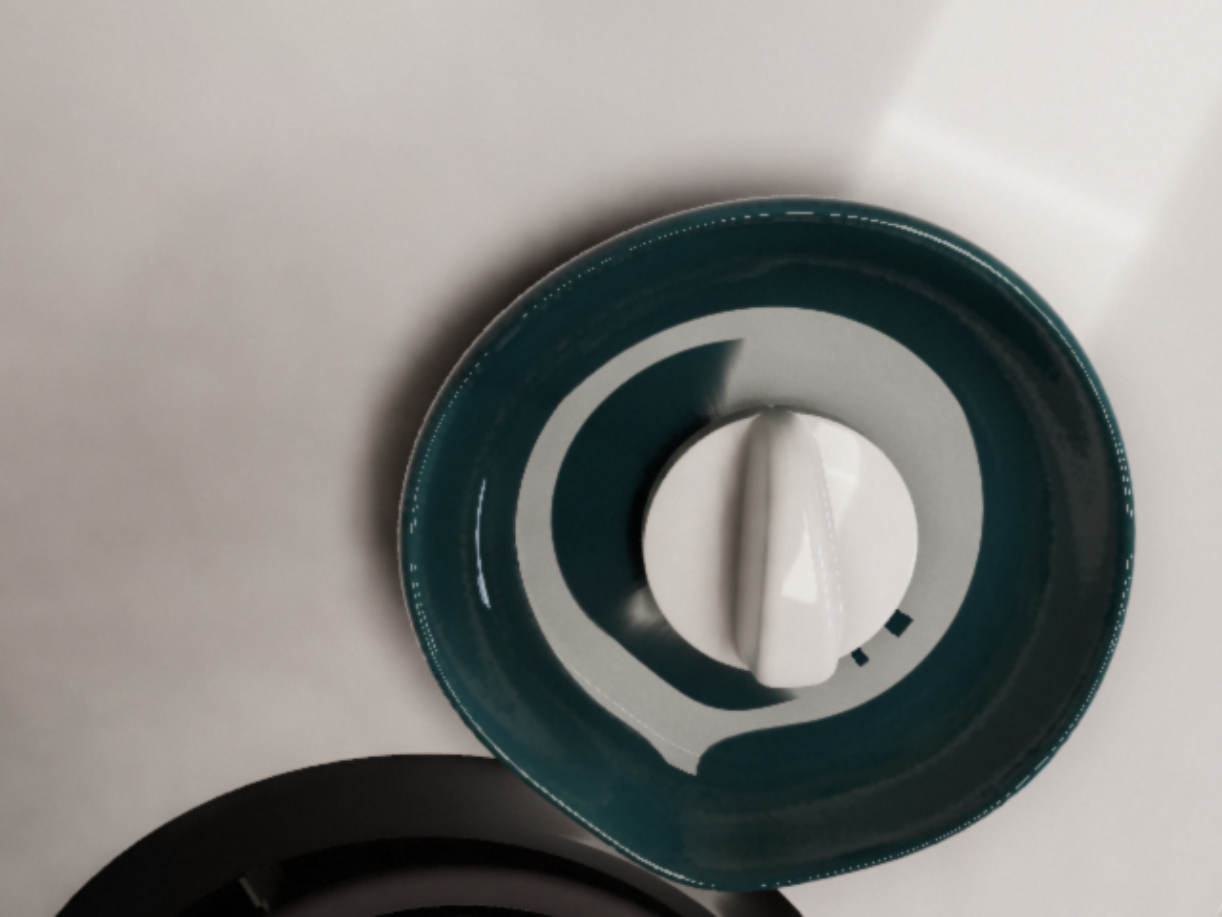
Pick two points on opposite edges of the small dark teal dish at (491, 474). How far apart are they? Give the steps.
Real span ~ 12.8 cm
Edges: (423, 657), (1118, 425)
Span in pixels = sqrt((1118 - 423)**2 + (657 - 425)**2) = 733 px
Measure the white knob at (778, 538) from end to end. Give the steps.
Real span ~ 5.0 cm
Edges: (681, 636), (874, 443)
Span in pixels = sqrt((874 - 681)**2 + (636 - 443)**2) = 273 px
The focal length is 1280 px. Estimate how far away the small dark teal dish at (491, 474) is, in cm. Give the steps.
Distance = focal length * real span / span in pixels = 1280 * 12.8 / 733 = 22.4 cm
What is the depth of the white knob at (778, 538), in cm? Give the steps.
Distance = focal length * real span / span in pixels = 1280 * 5.0 / 273 = 23.4 cm
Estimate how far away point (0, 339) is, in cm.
23.6
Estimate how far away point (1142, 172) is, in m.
0.232
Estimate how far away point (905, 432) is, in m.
0.236
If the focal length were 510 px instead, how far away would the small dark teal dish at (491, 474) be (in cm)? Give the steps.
Distance = focal length * real span / span in pixels = 510 * 12.8 / 733 = 8.9 cm
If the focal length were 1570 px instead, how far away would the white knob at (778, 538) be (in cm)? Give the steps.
Distance = focal length * real span / span in pixels = 1570 * 5.0 / 273 = 28.8 cm
